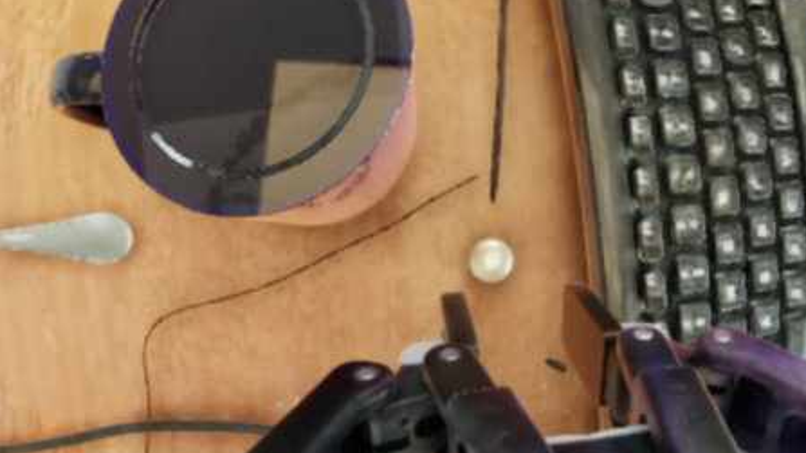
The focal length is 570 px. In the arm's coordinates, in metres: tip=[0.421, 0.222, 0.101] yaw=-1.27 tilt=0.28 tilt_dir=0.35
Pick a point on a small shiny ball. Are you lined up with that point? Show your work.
Small shiny ball: at (485, 264)
Going straight down, the gripper lands at: (489, 295)
Offset right in the picture ≈ -0.001 m
Offset up in the picture ≈ 0.013 m
Picture right, in the arm's axes = (cos(yaw), sin(yaw)) = (cos(-1.27), sin(-1.27)) = (0.296, -0.955)
Picture up, in the arm's axes = (-sin(yaw), cos(yaw)) = (0.955, 0.296)
Move = offset right × picture right + offset up × picture up = -0.001 × (0.296, -0.955) + 0.013 × (0.955, 0.296) = (0.012, 0.005) m
Goal = tip + move = (0.421, 0.222) + (0.012, 0.005) = (0.433, 0.227) m
Distance to move = √(0.012² + 0.005²) = 0.013 m
Lined up (within 0.02 m)? 0.013 < 0.02, so yes
